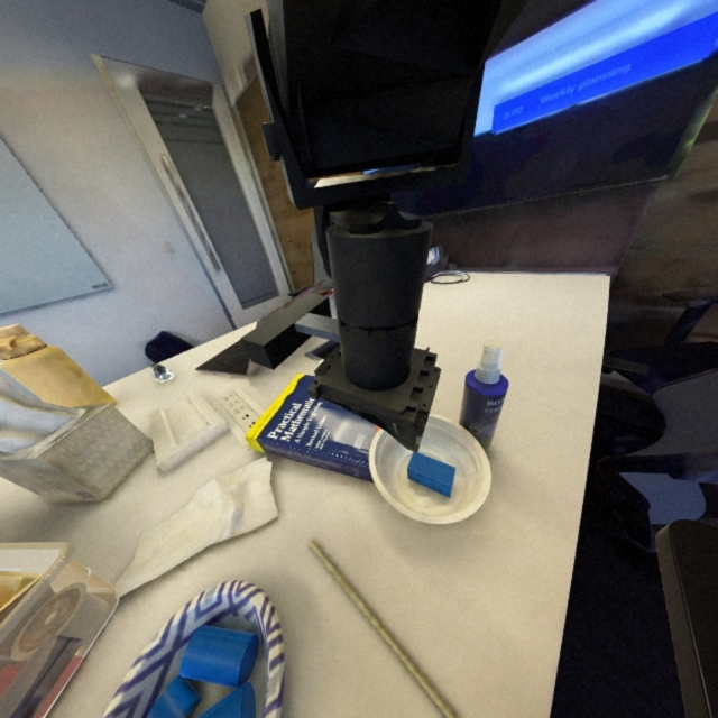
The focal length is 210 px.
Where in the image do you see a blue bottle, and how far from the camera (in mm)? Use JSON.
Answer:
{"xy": [491, 389], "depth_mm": 267}

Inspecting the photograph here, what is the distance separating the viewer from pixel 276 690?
169mm

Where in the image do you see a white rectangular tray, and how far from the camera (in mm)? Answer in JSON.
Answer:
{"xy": [181, 432], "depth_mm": 470}

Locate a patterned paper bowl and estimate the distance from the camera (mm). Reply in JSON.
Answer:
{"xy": [143, 690], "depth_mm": 188}

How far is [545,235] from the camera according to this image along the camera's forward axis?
94.1cm

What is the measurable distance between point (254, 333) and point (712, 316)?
1812 mm

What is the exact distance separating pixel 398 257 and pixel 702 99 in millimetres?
1217

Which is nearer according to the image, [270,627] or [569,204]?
[270,627]

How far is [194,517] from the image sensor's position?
319 mm

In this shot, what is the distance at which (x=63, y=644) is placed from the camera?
207mm

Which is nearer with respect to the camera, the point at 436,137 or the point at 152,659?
the point at 436,137

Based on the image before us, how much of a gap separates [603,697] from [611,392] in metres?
1.353

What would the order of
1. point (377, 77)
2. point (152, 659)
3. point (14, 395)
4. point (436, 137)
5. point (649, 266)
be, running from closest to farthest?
point (377, 77) < point (436, 137) < point (152, 659) < point (14, 395) < point (649, 266)

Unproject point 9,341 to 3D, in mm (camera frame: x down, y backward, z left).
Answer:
(-38, -461, 758)

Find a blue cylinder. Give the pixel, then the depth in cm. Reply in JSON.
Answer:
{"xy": [204, 661], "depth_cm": 19.1}

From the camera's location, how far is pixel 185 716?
0.179 m

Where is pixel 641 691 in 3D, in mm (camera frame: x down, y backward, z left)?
(838, -535, -711)

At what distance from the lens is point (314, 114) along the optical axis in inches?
3.06

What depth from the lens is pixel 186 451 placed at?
41.6 cm

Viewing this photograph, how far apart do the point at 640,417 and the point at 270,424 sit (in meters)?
1.819

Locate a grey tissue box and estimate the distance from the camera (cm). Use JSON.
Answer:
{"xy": [86, 448], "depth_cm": 35.5}

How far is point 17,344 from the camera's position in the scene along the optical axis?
469 millimetres

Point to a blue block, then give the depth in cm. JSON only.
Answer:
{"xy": [441, 482], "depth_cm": 28.2}
